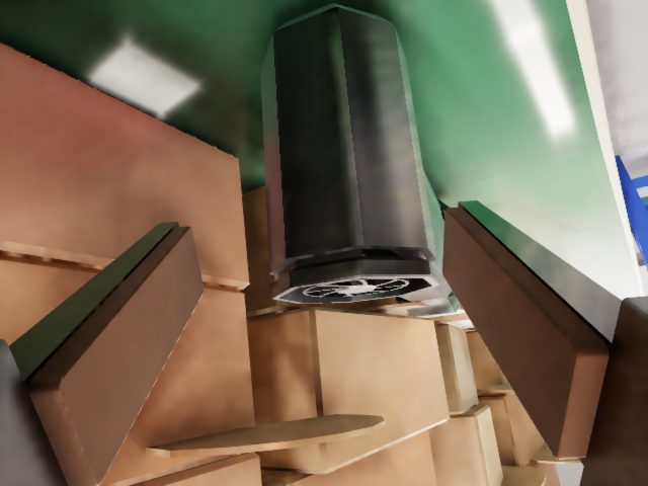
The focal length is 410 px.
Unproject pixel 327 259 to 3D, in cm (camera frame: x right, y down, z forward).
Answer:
(0.1, 0.3, 8.5)

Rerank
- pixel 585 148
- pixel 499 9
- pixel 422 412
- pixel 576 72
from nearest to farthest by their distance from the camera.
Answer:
pixel 499 9 < pixel 576 72 < pixel 585 148 < pixel 422 412

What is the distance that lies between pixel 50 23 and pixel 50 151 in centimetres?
3.1

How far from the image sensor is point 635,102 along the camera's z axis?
139.9 centimetres

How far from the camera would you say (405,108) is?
96 mm

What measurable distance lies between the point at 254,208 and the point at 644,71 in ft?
5.007

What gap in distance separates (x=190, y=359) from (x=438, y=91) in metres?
0.118

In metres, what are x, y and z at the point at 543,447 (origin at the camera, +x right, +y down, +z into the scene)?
(0.226, 0.211, 0.428)

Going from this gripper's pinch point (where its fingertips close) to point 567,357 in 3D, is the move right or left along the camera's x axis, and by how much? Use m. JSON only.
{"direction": "right", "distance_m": 0.025}

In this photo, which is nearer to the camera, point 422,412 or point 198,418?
point 198,418

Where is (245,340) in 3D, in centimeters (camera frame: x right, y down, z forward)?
(-2.8, 3.5, 14.8)

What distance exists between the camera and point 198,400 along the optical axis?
0.126 m

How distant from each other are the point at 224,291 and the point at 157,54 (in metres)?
0.077

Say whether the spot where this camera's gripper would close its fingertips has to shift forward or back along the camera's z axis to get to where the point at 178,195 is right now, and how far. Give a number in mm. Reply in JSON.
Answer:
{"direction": "forward", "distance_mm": 52}

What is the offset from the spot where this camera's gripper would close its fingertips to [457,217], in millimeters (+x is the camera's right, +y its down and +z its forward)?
(25, -6, -10)

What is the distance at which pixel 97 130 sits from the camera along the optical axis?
120 millimetres

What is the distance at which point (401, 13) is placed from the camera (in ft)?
0.352

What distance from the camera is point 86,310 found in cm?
5.3

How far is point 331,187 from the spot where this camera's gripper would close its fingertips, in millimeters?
13

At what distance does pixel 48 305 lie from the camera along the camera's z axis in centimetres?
9.9

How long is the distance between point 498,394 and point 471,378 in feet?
0.213

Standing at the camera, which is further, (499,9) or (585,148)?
(585,148)

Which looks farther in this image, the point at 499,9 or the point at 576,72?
the point at 576,72

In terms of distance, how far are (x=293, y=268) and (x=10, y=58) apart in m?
0.091

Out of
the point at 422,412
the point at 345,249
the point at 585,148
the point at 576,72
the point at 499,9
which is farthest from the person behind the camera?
the point at 422,412

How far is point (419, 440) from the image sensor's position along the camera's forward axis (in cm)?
23.0

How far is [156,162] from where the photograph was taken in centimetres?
13.4
